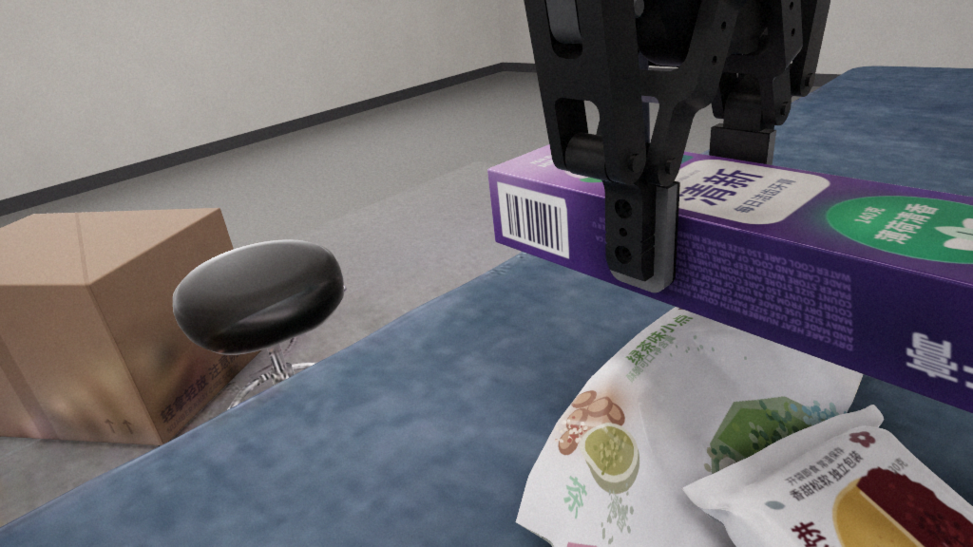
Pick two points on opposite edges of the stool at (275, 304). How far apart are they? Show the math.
True span ~ 28.8 cm
Opposite edges: (197, 345), (341, 270)
Apparent span = sqrt((341 - 197)**2 + (345 - 270)**2) = 162 px
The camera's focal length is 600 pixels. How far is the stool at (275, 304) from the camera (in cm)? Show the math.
Distance = focal length * true span / apparent span = 600 * 28.8 / 162 = 106.7 cm
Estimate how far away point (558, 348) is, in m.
0.338
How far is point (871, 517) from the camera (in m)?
0.187
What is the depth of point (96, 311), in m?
1.274
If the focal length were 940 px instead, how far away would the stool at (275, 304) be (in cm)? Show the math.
Distance = focal length * true span / apparent span = 940 * 28.8 / 162 = 167.1 cm
